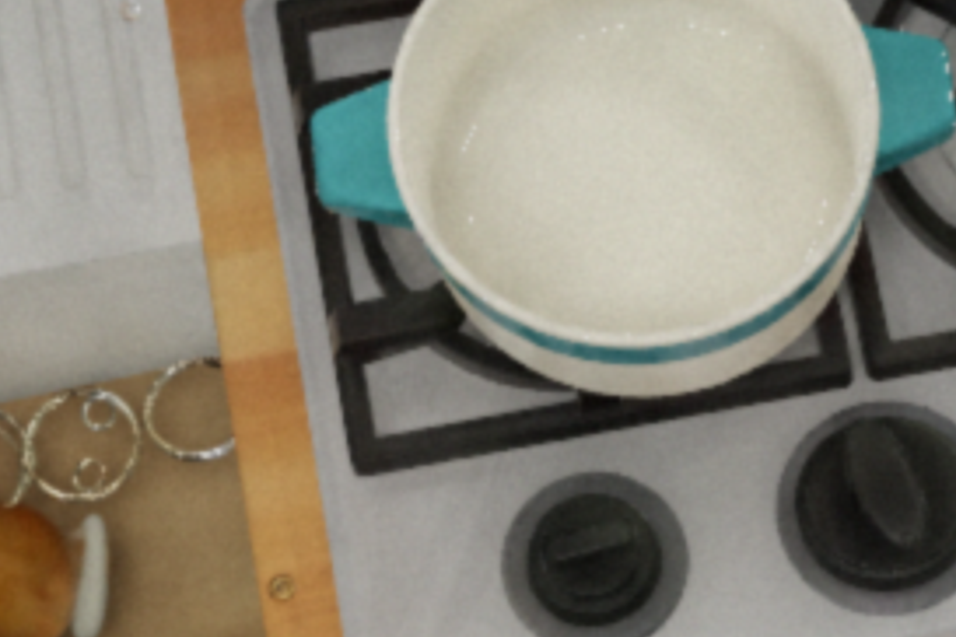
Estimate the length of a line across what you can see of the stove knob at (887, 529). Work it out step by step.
Real size ≈ 4.7 cm
Endpoints: (887, 417), (887, 591)
Size in the image = 591 − 417 = 174 px
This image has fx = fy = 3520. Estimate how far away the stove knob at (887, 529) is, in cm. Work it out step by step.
Distance from the camera = focal length × real size ÷ size in the image = 3520 × 4.7 ÷ 174 = 95.1 cm
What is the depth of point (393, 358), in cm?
95.3
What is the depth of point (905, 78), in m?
0.895
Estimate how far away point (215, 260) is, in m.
0.974
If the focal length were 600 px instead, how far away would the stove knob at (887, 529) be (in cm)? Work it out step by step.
Distance from the camera = focal length × real size ÷ size in the image = 600 × 4.7 ÷ 174 = 16.2 cm
